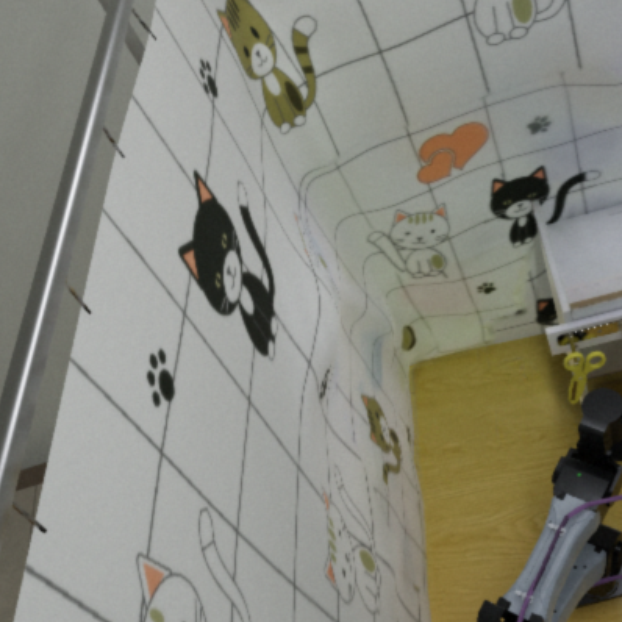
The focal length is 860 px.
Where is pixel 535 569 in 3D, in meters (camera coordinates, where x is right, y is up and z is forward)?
(0.291, -0.336, 1.088)

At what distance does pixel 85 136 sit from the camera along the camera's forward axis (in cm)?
64.3

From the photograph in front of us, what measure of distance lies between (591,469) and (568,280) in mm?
337

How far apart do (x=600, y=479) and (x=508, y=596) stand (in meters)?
0.204

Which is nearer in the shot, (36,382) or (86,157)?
(36,382)

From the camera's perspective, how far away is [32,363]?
1.696 feet

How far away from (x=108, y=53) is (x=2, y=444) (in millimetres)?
361

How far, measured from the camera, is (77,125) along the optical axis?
0.653m

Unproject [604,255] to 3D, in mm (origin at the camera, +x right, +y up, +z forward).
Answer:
(475, 90, 1357)

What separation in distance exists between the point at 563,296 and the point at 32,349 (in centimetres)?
90.9

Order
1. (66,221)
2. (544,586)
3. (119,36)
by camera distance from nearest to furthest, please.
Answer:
(66,221) → (119,36) → (544,586)

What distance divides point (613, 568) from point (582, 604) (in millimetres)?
116

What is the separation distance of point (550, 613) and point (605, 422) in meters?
0.256

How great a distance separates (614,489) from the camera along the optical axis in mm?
1136

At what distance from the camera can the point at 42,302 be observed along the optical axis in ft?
1.787

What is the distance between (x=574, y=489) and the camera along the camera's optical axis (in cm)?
113.7

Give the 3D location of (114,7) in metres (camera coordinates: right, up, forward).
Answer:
(-0.166, 0.259, 0.749)

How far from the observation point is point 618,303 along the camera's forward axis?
122.6cm

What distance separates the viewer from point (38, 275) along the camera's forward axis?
1.834ft

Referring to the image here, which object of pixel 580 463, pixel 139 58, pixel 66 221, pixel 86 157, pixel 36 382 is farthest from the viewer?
pixel 139 58

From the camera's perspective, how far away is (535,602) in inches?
41.83

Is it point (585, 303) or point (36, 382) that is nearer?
point (36, 382)

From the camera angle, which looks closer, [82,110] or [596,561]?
[82,110]
